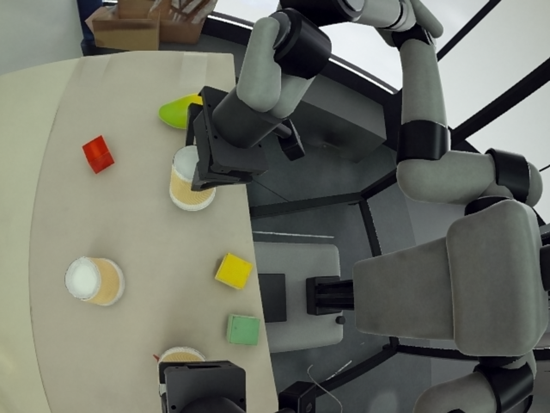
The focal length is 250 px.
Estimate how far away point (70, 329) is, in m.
0.255
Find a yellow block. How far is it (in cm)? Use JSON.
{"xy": [226, 274], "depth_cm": 33.1}
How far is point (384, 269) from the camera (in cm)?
44.4
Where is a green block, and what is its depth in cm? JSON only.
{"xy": [238, 331], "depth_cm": 30.9}
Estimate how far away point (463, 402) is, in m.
0.183
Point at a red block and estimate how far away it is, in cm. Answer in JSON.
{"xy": [100, 151], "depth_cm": 32.2}
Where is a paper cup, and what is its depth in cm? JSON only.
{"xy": [97, 275], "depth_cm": 23.8}
